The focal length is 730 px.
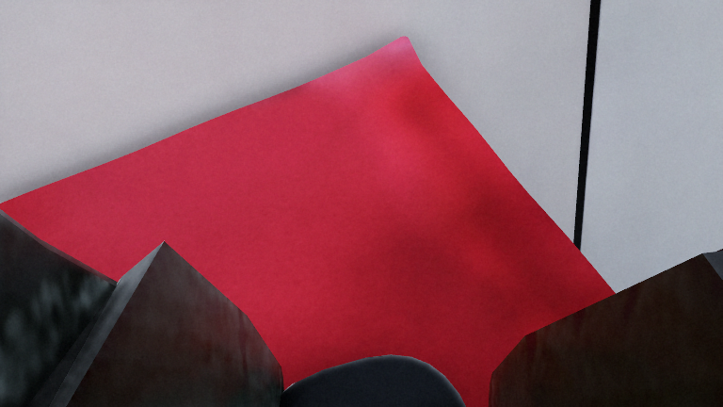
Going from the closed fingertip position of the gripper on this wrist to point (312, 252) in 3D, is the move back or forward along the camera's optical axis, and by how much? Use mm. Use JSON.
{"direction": "forward", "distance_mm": 78}

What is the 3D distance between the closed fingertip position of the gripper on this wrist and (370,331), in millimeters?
61

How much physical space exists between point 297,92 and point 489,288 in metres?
0.082

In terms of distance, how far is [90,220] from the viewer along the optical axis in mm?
182

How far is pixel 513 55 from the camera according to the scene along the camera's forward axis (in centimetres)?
22.8

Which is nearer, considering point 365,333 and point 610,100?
point 365,333

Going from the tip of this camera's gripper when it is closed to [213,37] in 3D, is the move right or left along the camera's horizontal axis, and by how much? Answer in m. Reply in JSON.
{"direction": "left", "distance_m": 0.040}

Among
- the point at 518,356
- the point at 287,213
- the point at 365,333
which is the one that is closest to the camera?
the point at 518,356

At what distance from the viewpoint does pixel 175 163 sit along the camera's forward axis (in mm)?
190

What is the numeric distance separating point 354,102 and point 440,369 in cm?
8.5

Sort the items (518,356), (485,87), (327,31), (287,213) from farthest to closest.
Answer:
(485,87)
(327,31)
(287,213)
(518,356)

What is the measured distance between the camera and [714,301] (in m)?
0.032

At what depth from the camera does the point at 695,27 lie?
25.0 cm

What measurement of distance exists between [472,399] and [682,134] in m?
0.196

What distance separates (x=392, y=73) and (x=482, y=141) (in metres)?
0.040

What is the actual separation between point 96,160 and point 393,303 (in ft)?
0.317

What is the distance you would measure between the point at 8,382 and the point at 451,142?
0.153 m

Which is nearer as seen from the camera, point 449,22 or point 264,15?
point 264,15

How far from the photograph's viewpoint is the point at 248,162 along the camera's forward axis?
18.8 centimetres

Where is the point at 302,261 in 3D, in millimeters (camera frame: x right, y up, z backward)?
(-13, -13, -163)

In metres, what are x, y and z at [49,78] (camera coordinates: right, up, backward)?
(-0.076, 0.030, -0.178)

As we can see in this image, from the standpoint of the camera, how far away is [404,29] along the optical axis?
20.7 centimetres

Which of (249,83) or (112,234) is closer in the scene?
(112,234)

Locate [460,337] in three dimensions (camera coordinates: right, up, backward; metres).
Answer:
(0.019, -0.026, -0.142)

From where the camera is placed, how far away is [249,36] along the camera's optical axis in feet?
0.625

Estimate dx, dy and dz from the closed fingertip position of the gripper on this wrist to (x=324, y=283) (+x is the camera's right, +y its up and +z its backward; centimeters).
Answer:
(-1.0, 0.0, -7.1)

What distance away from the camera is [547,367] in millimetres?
59
